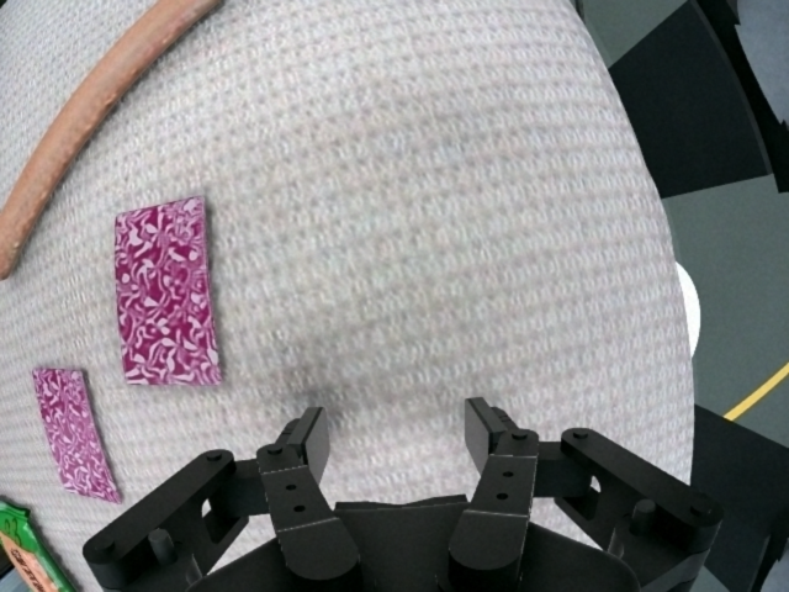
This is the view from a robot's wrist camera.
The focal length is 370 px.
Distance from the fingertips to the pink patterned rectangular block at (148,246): 14.2 cm.
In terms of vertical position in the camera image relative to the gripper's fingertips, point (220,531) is further down.
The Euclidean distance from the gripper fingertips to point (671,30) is 34.1 cm.
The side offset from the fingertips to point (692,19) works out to 21.8 cm right.
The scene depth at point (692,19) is 15.3 cm.
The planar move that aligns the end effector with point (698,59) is 22.8 cm right and 22.8 cm up.
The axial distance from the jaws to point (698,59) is 3.8 cm.
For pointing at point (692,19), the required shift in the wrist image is up.
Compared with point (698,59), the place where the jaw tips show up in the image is lower.
